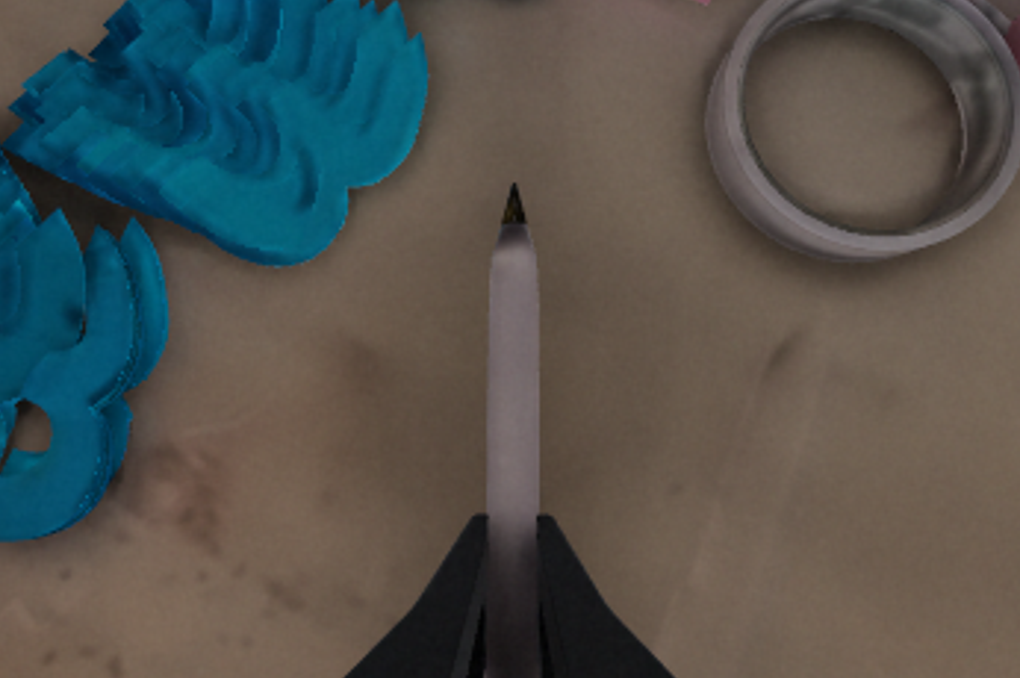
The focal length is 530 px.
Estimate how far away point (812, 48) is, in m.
0.18
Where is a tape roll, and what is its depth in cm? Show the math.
Position in the image: (1003, 140)
Edges: (722, 184), (1005, 42)
Size in pixels = sqrt((1005 - 722)^2 + (184 - 42)^2) = 317 px
True size: about 9.5 cm
Depth = focal length * true size / size in pixels = 530 * 9.5 / 317 = 15.9 cm
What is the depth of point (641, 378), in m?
0.17
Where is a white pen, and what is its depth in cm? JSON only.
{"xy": [511, 378], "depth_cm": 10.4}
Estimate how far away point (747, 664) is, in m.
0.15
